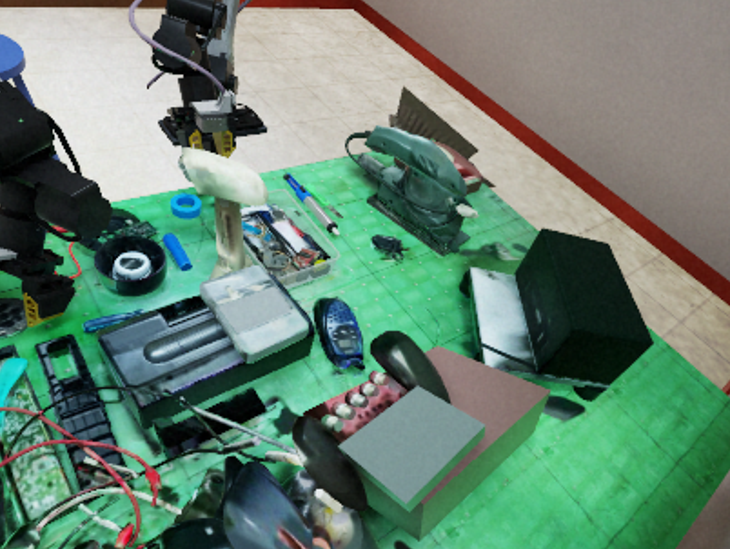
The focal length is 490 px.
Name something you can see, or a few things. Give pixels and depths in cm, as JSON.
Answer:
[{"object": "blue handheld radio", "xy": [344, 346], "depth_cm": 76.2}]

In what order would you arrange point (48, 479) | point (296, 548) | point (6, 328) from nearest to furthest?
point (296, 548) < point (48, 479) < point (6, 328)

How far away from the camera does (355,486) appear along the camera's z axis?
1.564ft

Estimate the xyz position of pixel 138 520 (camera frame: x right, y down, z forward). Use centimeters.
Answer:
(-24.2, 26.9, 54.4)

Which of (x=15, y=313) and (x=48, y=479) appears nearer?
(x=48, y=479)

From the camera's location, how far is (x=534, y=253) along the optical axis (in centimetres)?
87.4

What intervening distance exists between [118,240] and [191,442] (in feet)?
1.205

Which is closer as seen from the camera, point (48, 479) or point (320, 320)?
point (48, 479)

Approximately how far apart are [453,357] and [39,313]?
53.9cm

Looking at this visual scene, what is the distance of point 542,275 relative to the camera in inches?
32.75

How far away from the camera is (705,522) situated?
890 millimetres

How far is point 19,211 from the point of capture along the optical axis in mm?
646

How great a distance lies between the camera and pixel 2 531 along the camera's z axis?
0.533m

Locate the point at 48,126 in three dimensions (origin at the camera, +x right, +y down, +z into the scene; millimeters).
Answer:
(-370, -171, 626)

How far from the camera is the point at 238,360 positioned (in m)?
0.669

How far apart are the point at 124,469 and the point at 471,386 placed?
16.37 inches

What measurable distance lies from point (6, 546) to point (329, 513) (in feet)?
1.072

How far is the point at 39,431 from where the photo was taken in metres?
0.612
